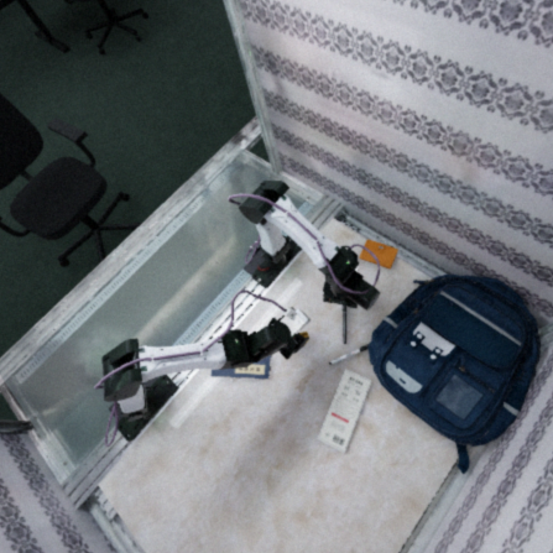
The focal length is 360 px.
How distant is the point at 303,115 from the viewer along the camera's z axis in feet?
3.356

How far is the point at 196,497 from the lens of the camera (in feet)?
3.220

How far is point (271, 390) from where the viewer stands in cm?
105.8

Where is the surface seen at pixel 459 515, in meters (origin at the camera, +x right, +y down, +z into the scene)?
(0.416, 0.541, 0.810)

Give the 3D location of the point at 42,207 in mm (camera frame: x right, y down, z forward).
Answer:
(-1283, -383, 1976)

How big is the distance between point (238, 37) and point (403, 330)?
0.908 meters

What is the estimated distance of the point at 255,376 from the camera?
1071 millimetres

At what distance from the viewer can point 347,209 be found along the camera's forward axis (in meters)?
1.280

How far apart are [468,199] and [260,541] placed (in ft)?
3.244

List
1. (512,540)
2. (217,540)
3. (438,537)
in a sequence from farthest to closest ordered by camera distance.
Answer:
(217,540) → (438,537) → (512,540)

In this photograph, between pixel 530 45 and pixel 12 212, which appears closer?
pixel 530 45

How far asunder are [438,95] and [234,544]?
1140 millimetres

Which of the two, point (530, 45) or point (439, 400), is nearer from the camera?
point (530, 45)

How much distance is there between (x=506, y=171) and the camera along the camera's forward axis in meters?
0.700

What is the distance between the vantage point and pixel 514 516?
61.4 cm

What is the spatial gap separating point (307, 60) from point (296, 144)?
343 mm

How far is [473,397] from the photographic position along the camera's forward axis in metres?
0.889

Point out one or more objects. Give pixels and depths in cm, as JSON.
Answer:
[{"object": "dark blue backpack", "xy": [448, 353], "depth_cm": 94.9}, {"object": "white packet", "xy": [329, 433], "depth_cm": 97.4}]
